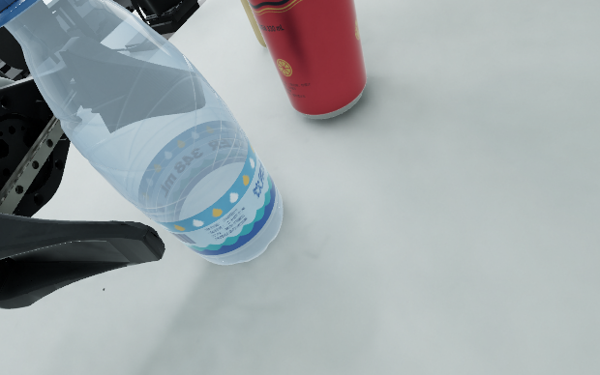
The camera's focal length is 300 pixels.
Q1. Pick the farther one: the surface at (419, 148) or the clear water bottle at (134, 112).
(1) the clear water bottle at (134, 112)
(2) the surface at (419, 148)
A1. 2

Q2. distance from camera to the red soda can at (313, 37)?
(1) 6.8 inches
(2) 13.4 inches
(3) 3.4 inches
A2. 1

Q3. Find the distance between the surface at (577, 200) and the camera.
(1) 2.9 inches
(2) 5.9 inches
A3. 2

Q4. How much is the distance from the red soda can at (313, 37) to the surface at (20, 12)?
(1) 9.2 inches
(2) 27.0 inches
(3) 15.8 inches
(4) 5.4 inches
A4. 4

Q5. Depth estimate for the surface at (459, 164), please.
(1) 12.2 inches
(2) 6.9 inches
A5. 2

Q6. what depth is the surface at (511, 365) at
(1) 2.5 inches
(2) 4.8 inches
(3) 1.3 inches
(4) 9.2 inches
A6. 2

